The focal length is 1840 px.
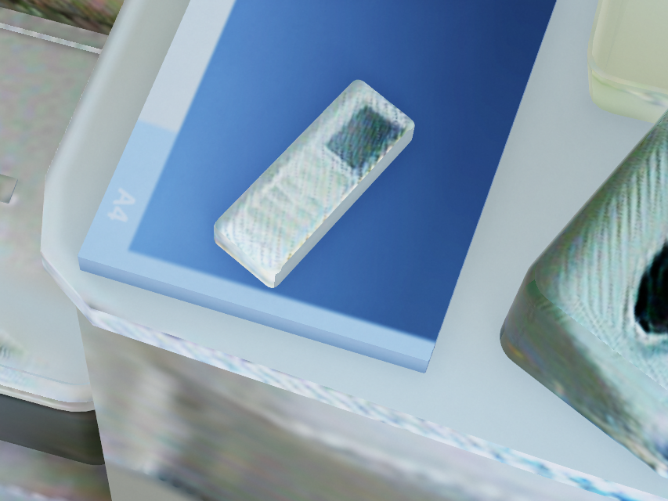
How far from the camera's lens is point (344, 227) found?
968 millimetres

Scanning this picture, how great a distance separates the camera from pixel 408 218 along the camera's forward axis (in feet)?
3.189

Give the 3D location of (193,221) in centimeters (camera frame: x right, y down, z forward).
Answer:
(-7.4, -1.5, 96.5)

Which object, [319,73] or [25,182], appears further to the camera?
[25,182]

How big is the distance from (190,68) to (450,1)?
15.1 cm

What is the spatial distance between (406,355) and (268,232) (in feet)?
0.312

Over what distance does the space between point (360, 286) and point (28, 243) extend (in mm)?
642

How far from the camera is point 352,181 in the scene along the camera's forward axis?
3.153 feet

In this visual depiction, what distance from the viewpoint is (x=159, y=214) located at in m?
0.965

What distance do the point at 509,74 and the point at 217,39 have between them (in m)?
0.162

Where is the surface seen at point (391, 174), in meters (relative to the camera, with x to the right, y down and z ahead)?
(0.030, -0.040, 0.982)

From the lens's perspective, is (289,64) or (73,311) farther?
(73,311)

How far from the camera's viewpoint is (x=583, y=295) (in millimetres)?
882

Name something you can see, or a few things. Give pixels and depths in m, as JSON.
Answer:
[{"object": "white remote control", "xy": [317, 182], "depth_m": 0.959}]

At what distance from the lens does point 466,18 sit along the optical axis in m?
1.025

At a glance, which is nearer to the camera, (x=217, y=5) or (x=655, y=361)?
(x=655, y=361)

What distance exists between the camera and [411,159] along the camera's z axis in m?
0.987

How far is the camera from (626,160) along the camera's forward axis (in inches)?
36.19
